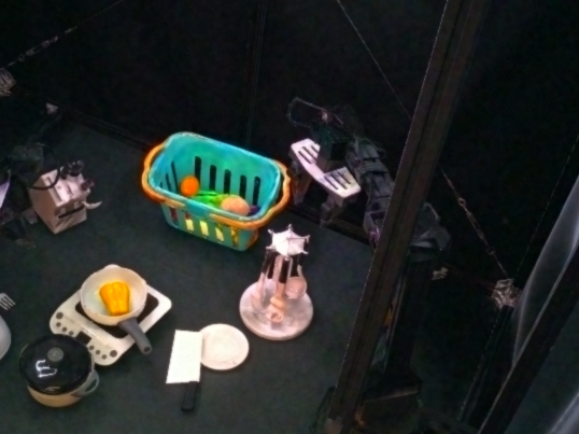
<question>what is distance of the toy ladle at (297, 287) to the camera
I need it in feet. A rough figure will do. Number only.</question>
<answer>6</answer>
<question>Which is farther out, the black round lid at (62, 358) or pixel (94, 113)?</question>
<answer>pixel (94, 113)</answer>
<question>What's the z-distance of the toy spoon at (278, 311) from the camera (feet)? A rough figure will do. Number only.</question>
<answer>6</answer>
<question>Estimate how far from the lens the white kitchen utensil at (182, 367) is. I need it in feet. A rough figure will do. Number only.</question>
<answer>5</answer>
